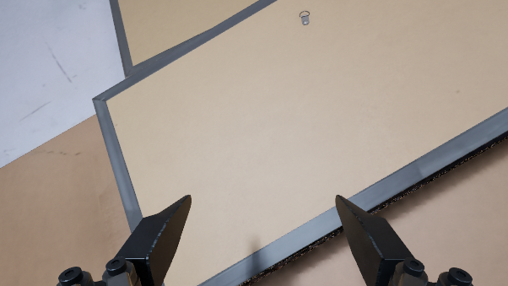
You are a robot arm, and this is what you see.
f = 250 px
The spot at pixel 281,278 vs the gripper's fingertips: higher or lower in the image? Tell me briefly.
In the image, the spot at pixel 281,278 appears lower than the gripper's fingertips.
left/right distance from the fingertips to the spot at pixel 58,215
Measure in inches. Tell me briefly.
13.4 inches to the left to line up with the spot at pixel 58,215.
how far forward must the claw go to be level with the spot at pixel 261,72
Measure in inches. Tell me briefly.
Close to 7.2 inches.
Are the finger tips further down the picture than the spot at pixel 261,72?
Yes.
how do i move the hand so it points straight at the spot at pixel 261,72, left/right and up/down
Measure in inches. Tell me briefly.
Go 0.1 inches to the left and 2.4 inches up.
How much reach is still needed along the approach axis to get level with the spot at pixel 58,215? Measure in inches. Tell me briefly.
Approx. 8.5 inches.
